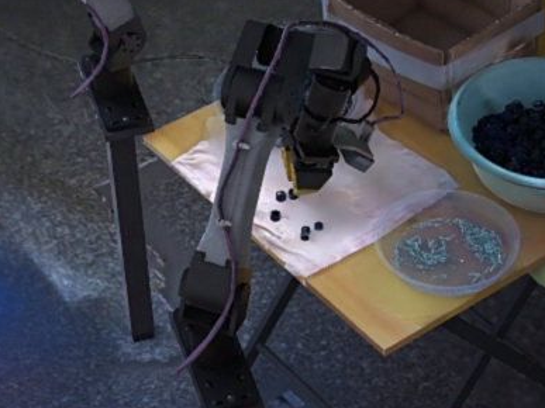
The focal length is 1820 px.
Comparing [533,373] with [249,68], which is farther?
[533,373]

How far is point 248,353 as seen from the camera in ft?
10.354

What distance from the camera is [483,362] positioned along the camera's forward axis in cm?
285.6

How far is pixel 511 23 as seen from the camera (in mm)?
2824

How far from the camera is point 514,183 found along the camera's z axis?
8.565ft

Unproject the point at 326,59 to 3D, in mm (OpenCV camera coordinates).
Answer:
(74, -199, 2501)

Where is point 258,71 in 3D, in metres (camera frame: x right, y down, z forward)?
(-0.018, -0.173, 2.364)

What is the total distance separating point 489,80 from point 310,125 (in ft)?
1.101

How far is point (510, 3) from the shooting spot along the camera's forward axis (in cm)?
292.3

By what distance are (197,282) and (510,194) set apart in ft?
1.793

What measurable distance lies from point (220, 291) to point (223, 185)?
0.460 feet

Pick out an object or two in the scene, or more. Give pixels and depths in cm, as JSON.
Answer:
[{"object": "blue basin", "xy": [541, 78], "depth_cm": 283.0}, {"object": "clear bowl", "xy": [489, 210], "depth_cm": 265.6}]

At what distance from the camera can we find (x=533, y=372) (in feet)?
9.637

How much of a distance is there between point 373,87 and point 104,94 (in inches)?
16.97

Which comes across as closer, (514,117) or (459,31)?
(514,117)

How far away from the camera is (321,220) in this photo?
269.2cm

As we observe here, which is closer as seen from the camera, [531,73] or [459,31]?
[531,73]

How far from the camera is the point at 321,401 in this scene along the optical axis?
9.999 feet
